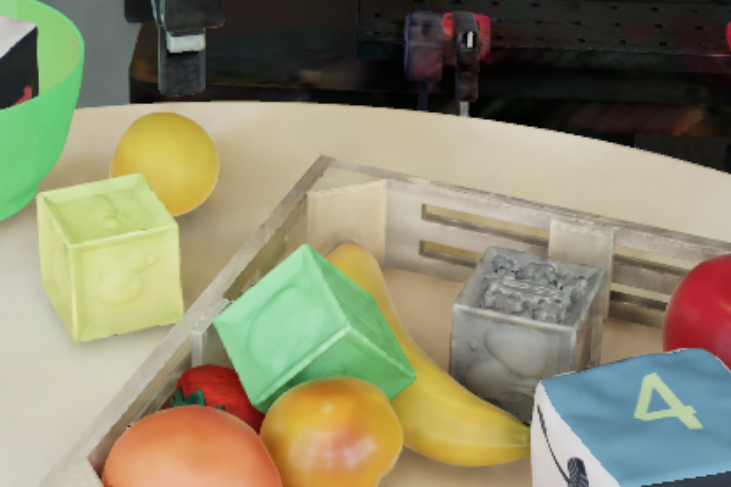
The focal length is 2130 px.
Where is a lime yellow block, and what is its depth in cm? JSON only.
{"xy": [123, 234], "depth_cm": 97.9}
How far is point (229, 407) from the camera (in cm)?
88.1
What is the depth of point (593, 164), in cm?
114.8
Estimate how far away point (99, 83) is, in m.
2.129
